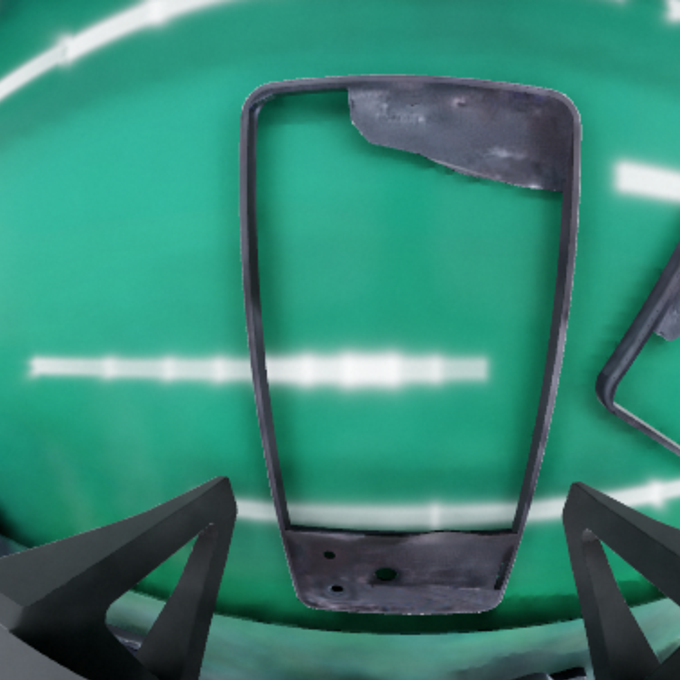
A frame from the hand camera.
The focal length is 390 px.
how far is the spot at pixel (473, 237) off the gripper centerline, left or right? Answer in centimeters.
Right by 1.7 centimeters.
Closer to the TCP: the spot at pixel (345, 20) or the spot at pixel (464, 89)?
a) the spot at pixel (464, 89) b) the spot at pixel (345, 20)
a) the spot at pixel (464, 89)
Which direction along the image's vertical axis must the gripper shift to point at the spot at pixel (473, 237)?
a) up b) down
a) up
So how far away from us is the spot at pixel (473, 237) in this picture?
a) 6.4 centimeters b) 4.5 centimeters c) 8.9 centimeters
c) 8.9 centimeters
